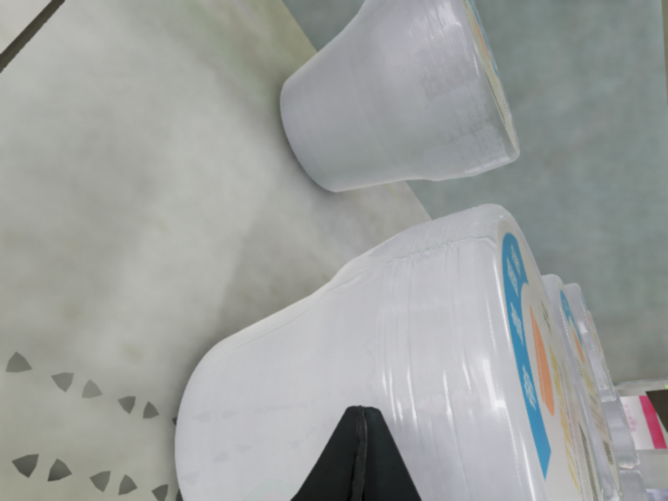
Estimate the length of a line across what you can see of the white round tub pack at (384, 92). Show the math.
Actual size ≈ 15.1 cm
Edges: (280, 107), (500, 77)
Size in pixels = √((500 − 280)² + (107 − 77)²) = 222 px
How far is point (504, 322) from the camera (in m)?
0.10
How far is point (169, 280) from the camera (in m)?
0.20
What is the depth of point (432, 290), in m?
0.12
